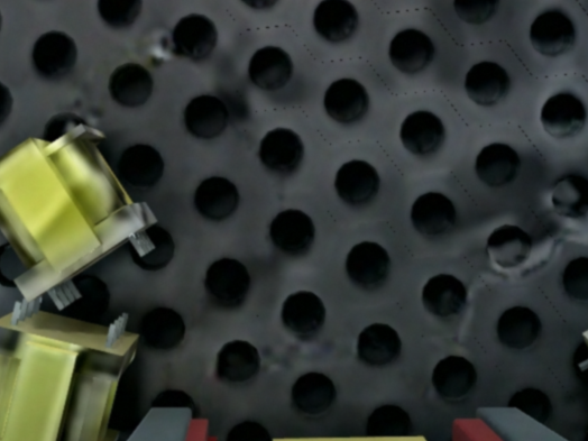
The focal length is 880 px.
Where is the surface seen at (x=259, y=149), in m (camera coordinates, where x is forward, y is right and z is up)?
(0.107, -0.004, 0.009)

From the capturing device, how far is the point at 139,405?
107mm

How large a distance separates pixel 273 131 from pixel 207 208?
0.041 ft

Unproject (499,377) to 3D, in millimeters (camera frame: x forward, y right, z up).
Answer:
(110, 25, -19)

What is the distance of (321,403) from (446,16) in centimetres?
5.0

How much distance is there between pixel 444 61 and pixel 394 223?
0.021 meters

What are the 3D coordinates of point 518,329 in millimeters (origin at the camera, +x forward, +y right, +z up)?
(111, 28, -13)

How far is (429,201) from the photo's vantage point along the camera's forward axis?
11.0 cm

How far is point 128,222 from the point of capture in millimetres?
91

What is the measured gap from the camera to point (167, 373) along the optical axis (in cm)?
10.7

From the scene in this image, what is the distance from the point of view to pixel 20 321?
9.6 centimetres

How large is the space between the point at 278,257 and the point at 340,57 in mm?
25

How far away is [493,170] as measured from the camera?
11.1 cm

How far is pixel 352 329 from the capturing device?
4.27 inches

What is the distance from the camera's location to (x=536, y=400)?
0.112m

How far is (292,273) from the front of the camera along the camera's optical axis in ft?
0.354
